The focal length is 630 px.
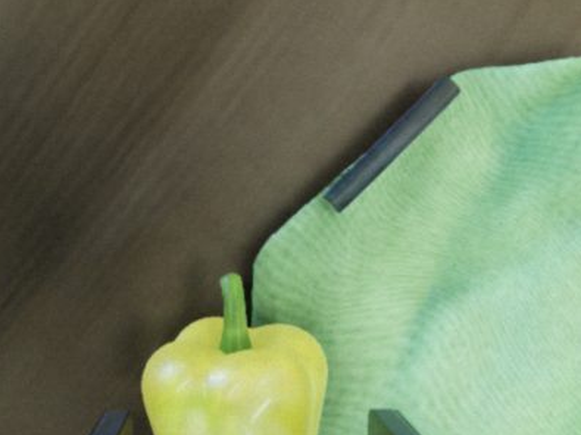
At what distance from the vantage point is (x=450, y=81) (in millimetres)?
184

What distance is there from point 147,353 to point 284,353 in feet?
0.179

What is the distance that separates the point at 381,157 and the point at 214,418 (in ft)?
0.278

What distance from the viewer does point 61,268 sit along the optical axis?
0.184m

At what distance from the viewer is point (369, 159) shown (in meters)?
0.181

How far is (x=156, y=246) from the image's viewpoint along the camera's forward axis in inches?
7.42

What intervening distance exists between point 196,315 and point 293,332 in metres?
0.037

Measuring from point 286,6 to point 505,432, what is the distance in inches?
5.57

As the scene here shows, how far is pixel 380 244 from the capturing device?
7.64 inches

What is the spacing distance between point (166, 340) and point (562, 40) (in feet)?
0.503

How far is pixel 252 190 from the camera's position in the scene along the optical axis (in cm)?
19.3

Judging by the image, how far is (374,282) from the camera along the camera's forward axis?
0.638ft

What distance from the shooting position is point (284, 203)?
194mm

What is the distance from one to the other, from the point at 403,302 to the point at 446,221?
28 mm

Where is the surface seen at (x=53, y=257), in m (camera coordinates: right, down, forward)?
(-0.072, 0.012, 0.184)

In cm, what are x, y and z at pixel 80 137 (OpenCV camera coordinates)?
(-6.4, -2.4, 18.5)

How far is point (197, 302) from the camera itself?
0.190 meters

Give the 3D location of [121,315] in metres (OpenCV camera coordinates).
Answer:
(-0.051, 0.030, 0.187)
